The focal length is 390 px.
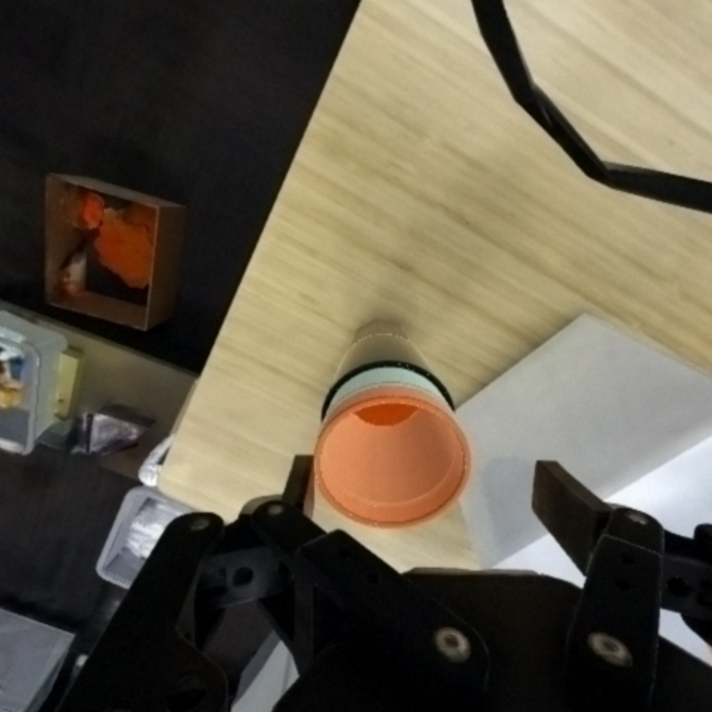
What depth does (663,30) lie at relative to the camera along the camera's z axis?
0.26 m

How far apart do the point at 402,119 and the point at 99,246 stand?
45.65 inches

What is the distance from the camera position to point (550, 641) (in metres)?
0.07

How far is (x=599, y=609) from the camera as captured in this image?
0.07m

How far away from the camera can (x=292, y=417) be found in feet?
1.23

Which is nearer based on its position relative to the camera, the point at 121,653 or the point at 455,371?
the point at 121,653

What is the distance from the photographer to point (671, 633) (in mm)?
235

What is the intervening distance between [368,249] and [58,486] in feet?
5.89

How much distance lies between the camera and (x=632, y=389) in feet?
0.78

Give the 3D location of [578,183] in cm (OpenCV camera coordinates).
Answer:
(16.9, -13.1, 29.4)

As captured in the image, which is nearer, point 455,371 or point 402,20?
point 402,20

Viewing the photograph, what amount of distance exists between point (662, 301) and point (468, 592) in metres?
0.35

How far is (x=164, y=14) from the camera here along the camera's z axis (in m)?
0.97

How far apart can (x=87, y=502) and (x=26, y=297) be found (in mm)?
836

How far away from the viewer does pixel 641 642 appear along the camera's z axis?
0.211 ft

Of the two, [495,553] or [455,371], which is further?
[455,371]

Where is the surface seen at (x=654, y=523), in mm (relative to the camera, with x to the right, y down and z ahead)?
(80, 45, 105)
